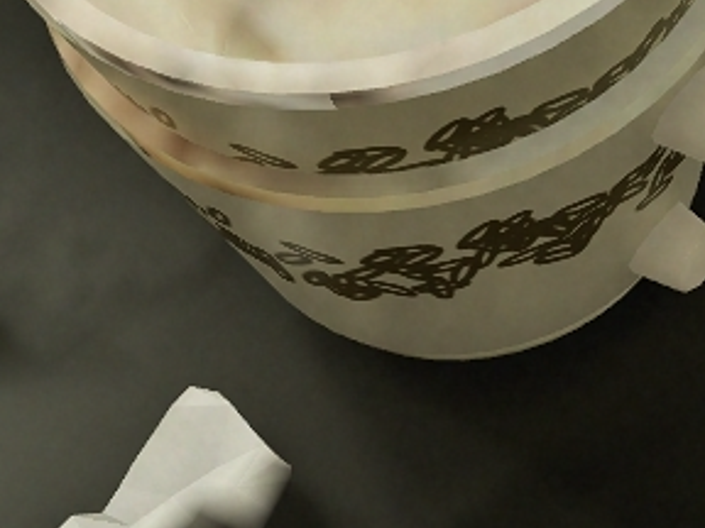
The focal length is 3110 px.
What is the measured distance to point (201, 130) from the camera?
0.259m

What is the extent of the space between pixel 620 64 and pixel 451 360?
0.057 metres

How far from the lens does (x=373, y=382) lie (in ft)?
1.007

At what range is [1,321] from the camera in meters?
0.319

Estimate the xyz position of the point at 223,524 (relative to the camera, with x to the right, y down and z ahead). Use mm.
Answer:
(-12, 25, 298)

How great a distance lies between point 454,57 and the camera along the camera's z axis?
24.3cm

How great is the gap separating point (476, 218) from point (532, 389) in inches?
1.65

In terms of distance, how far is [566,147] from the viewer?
25.9 cm

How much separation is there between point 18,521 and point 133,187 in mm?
40

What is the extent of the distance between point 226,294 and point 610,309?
0.129ft

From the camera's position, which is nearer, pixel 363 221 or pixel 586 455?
pixel 363 221

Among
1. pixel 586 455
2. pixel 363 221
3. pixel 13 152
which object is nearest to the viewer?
pixel 363 221

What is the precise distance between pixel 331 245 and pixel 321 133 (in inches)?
0.85

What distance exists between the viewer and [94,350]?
0.315 metres

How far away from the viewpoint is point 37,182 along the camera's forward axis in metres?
0.327

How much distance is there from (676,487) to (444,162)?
5.2 centimetres

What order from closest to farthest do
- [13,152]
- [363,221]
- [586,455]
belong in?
[363,221], [586,455], [13,152]

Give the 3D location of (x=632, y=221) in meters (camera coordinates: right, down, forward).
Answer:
(0.026, -0.004, 0.284)

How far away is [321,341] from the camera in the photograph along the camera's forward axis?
0.310 metres

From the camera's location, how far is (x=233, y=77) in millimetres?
247

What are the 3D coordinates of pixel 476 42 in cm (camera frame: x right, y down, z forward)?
(1.0, -1.7, 24.4)
